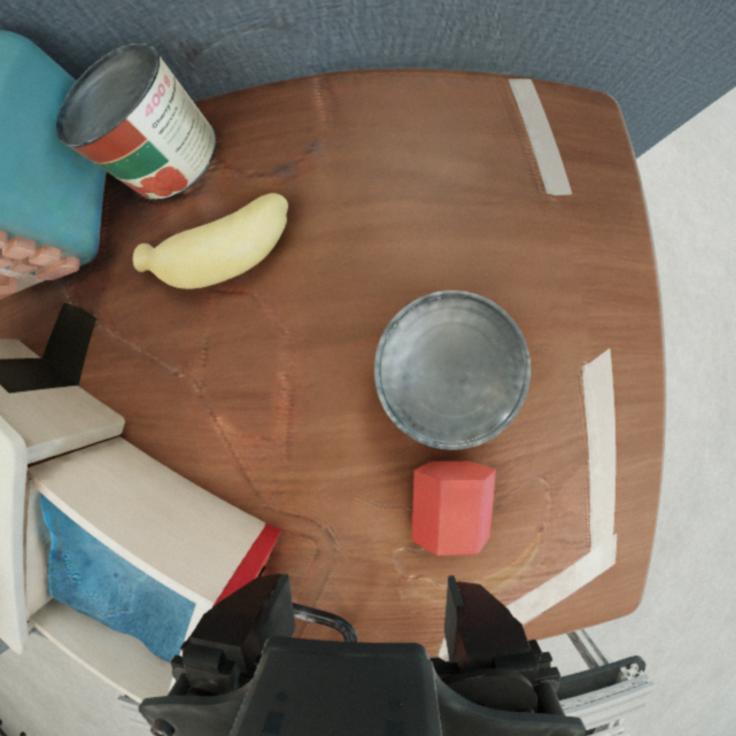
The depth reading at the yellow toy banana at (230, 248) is 18.3cm.
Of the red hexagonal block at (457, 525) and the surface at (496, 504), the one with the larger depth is the surface at (496, 504).
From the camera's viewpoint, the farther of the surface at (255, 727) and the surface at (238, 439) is the surface at (238, 439).
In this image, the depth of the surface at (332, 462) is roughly 21.0cm.
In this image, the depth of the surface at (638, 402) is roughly 20.3cm.
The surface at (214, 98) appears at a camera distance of 20.9cm.
